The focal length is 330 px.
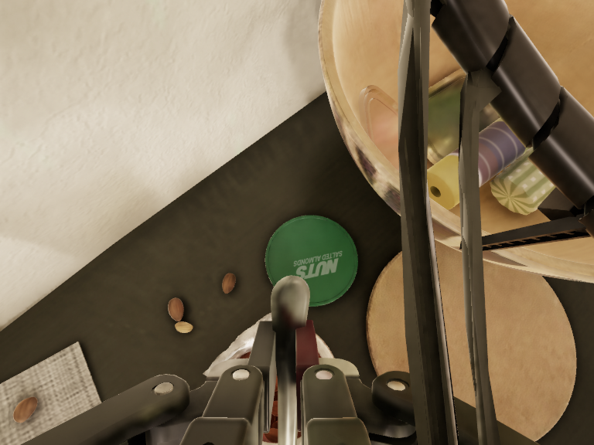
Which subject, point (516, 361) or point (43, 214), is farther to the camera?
point (516, 361)

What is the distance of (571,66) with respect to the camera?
31.5cm

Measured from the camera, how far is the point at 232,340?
0.29 meters

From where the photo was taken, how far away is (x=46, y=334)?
0.953 ft

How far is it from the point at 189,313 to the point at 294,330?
20.5cm

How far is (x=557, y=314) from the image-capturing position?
11.71 inches

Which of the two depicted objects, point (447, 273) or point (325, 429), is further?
point (447, 273)

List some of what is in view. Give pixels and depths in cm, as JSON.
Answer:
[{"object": "green can lid", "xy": [332, 256], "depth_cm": 31.3}, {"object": "spilt almond", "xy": [176, 308], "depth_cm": 29.2}]

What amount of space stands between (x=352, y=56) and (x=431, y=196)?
144 millimetres

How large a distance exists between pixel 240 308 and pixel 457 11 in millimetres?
284

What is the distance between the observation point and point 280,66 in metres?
0.29

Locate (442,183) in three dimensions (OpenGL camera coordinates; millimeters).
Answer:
(123, 33, -279)

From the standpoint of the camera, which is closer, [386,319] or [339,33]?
[339,33]

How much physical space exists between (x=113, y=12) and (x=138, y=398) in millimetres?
182

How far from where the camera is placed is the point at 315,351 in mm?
107

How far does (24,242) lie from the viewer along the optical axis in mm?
240

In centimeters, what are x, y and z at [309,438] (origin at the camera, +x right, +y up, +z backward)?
(0.2, -4.1, -6.2)

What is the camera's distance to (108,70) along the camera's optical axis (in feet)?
0.62
